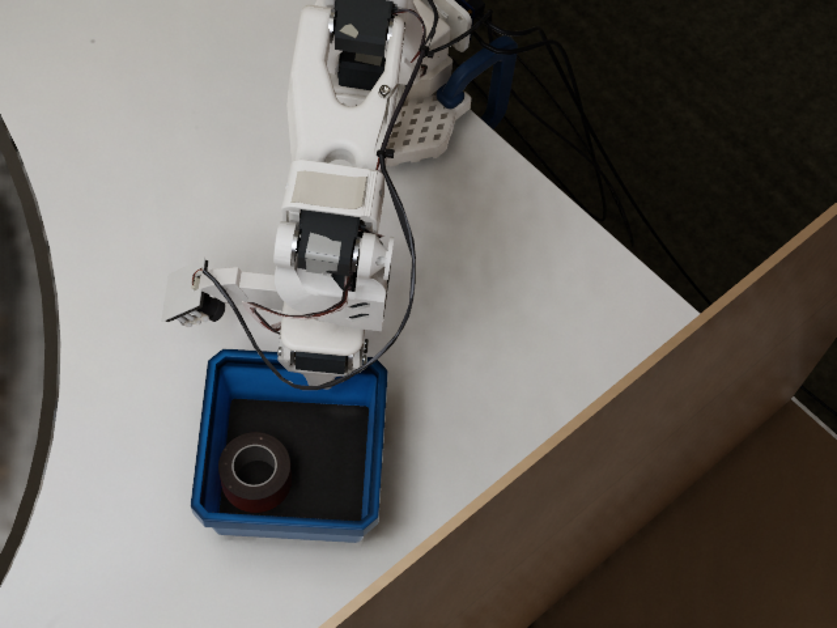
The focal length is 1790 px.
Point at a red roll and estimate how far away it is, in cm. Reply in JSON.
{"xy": [258, 500], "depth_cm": 110.0}
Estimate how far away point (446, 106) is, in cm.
124.4
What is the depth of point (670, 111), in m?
2.17
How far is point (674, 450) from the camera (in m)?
0.95
